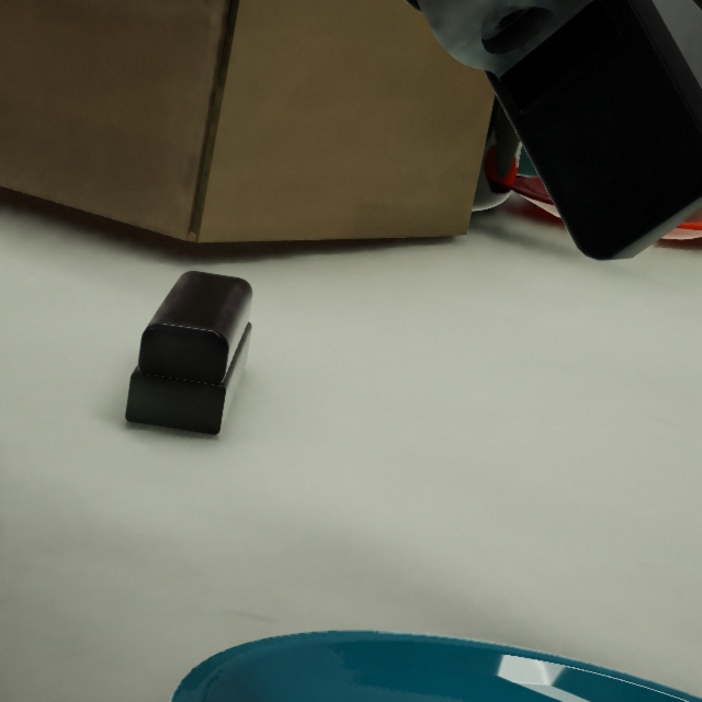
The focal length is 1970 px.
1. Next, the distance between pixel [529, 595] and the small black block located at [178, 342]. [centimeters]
10.1 centimeters
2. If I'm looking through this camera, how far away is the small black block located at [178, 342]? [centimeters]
40.4 centimeters
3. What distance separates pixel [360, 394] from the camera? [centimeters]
46.2 centimeters
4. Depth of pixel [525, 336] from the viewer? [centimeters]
55.8 centimeters
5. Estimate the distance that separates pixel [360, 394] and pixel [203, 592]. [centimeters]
15.0 centimeters
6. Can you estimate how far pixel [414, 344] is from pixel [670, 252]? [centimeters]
25.7 centimeters
